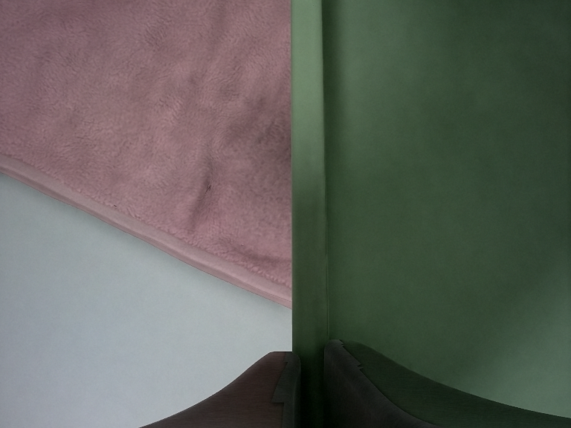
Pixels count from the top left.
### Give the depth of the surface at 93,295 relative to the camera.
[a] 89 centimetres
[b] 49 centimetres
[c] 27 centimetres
c

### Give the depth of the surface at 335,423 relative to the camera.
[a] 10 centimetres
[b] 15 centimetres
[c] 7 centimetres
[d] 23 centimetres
c

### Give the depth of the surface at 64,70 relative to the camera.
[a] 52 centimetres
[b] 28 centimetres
b

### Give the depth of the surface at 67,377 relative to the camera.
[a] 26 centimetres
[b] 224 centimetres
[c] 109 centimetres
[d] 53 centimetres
a

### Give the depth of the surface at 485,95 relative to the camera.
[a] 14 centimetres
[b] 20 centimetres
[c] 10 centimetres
a

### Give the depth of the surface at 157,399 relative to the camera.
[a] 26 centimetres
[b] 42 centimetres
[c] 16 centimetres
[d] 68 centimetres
a

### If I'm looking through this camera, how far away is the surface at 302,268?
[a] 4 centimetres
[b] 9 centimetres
b

